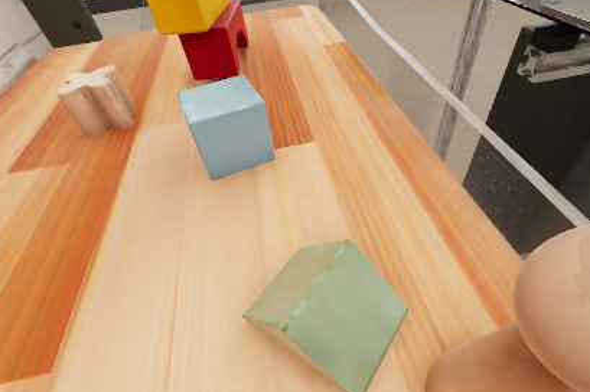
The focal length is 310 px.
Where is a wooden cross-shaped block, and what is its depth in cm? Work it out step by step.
Pixel: (97, 110)
Edges: (72, 116), (126, 86)
Span in the image = √((126 − 72)² + (116 − 86)²) = 62 px
Actual span ≈ 3.2 cm
Distance from the camera = focal length × actual span ÷ span in the image = 310 × 3.2 ÷ 62 = 16.0 cm
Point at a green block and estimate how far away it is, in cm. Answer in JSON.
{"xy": [307, 299], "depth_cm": 7.3}
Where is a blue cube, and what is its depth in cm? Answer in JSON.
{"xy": [215, 121], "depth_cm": 11.7}
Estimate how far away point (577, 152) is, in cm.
35.2
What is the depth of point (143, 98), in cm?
19.4
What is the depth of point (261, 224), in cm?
11.6
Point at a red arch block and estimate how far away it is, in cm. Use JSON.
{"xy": [204, 52], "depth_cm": 19.0}
